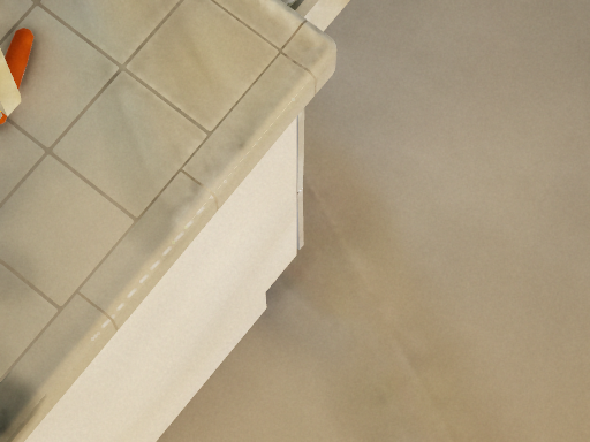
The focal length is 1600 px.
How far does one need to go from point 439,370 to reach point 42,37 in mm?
1042

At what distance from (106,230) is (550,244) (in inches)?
43.60

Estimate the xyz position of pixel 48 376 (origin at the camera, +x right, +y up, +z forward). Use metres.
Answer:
(-0.229, -0.146, 1.496)

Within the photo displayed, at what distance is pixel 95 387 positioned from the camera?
1823 mm

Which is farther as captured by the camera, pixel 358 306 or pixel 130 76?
pixel 358 306

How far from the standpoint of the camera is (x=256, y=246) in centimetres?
207.9

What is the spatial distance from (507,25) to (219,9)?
107.3cm

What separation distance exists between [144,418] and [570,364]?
66.9cm

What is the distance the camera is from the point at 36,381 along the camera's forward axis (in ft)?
4.908

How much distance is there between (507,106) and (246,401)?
0.627 meters

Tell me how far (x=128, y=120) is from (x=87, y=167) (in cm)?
6.2

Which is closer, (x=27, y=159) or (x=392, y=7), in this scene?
(x=27, y=159)

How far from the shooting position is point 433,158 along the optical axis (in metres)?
2.523

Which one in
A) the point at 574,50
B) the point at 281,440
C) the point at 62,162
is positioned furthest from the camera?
the point at 574,50

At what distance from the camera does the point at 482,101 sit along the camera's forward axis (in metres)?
2.549

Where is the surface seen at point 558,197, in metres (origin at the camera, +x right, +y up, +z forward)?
(0.411, 0.037, 2.506)

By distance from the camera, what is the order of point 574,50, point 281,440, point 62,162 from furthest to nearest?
point 574,50 → point 281,440 → point 62,162

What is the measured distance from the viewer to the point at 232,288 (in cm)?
212.4

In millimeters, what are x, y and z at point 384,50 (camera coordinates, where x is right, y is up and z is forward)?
(143, 275, 2574)

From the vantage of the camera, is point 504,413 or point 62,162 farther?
point 504,413

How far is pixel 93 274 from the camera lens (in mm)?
1527

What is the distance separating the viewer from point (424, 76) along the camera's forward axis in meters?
2.561

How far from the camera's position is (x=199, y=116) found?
1571 millimetres
